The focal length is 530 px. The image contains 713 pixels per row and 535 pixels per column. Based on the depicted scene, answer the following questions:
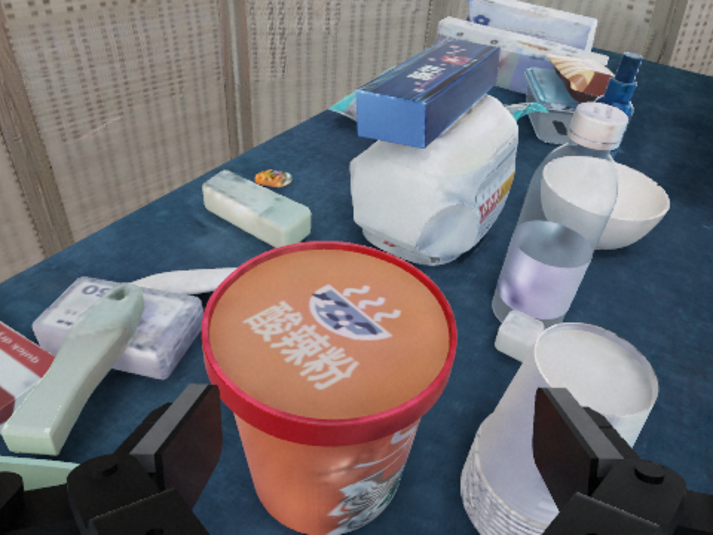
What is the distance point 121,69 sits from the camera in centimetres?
108.3

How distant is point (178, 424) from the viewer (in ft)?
0.389

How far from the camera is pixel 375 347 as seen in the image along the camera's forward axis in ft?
0.769

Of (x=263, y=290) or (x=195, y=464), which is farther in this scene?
(x=263, y=290)

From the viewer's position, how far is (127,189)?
1.226 meters

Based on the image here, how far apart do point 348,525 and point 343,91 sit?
1223 millimetres

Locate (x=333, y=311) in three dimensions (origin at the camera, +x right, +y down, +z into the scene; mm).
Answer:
(-11, 21, 250)

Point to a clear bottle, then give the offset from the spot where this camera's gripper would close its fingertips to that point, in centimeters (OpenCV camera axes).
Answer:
[548,278], offset (13.0, -3.2, 21.9)

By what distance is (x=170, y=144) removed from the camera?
1255 millimetres

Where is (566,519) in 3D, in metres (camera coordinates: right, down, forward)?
(0.031, 0.037, 0.076)

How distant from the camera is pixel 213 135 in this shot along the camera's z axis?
4.387 ft

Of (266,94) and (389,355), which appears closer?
(389,355)

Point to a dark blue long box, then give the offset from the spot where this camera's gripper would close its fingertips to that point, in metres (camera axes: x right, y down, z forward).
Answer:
[424, 89], offset (0.041, -0.163, 0.217)

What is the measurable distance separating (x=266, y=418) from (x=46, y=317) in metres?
0.223

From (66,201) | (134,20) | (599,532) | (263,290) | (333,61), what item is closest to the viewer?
(599,532)

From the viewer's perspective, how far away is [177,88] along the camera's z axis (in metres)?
1.199

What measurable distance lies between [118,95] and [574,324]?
1107 mm

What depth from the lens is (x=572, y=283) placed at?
0.373 meters

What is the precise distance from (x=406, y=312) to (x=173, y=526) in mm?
184
